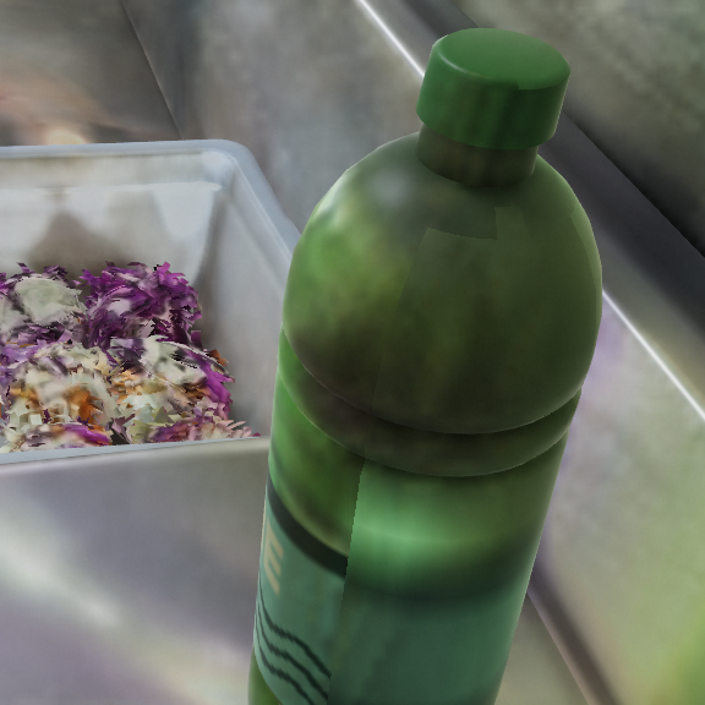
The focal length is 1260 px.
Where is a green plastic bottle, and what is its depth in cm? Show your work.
Pixel: (397, 520)
Endpoints: (273, 407), (567, 436)
Size in pixels = sqrt((567 - 273)^2 + (436 - 407)^2) = 295 px
True size: about 7.3 cm
Distance from the camera = focal length * true size / size in pixels = 1260 * 7.3 / 295 = 31.2 cm
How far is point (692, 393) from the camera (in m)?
0.376
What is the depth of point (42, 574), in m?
0.471
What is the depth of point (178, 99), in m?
1.017
